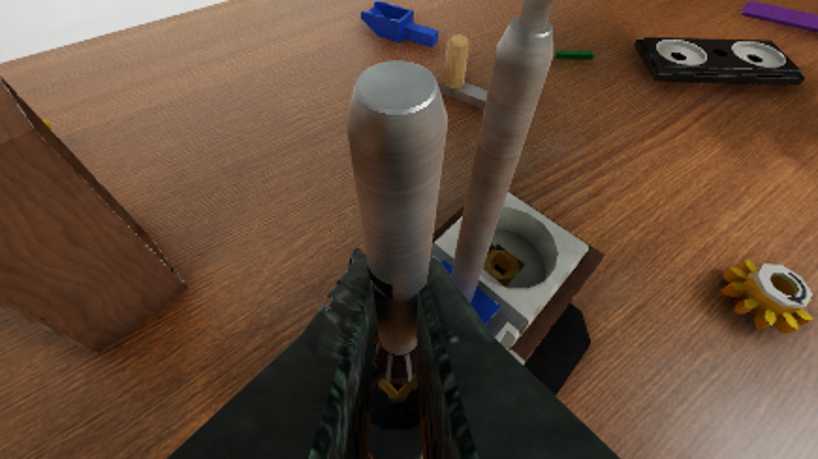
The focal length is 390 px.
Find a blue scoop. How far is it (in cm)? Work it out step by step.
Location: (397, 29)
Endpoints: (361, 13), (437, 35)
Size in the image = sqrt((437 - 361)^2 + (35 - 13)^2) = 79 px
Actual size ≈ 8.2 cm
Distance = focal length * actual size / size in the image = 390 * 8.2 / 79 = 40.5 cm
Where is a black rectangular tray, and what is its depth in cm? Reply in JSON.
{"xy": [702, 64], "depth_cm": 34.4}
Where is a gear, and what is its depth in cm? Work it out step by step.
Location: (775, 292)
Endpoints: (763, 328), (773, 265)
Size in the image = sqrt((773 - 763)^2 + (328 - 265)^2) = 64 px
Actual size ≈ 3.4 cm
Distance = focal length * actual size / size in the image = 390 * 3.4 / 64 = 20.7 cm
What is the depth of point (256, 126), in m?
0.318
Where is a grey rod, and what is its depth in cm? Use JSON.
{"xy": [410, 128], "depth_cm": 4.1}
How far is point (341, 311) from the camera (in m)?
0.071
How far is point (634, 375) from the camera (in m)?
0.200
